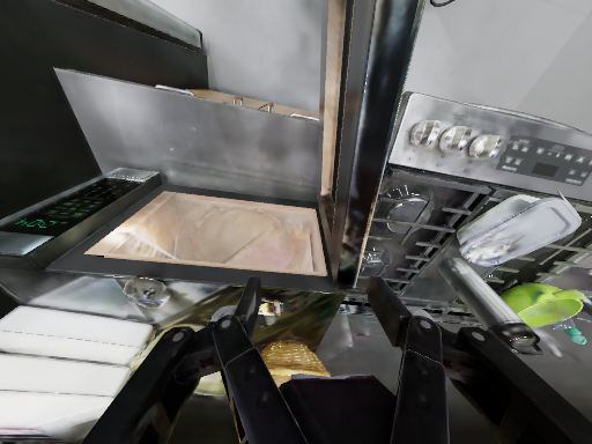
vertical distance from gripper axis to the spot at pixel [355, 184] (gripper frame)? Report lengths in cm. Round it. Digits only. Count up as positive.
+7
how far in front of the tool tip is the spot at pixel [362, 76], along the approach
Report lengths in cm. Round it. Digits only.
4
Figure out the distance from the fingertips to the spot at pixel [0, 402]. Report lengths in cm. Round it. Digits only.
43
Does the robot need to move its hand up or down, as its camera sees things, to point at the spot at pixel [362, 76]?
up
With respect to the gripper, is the spot at pixel [355, 184] located on the left or on the right?
right
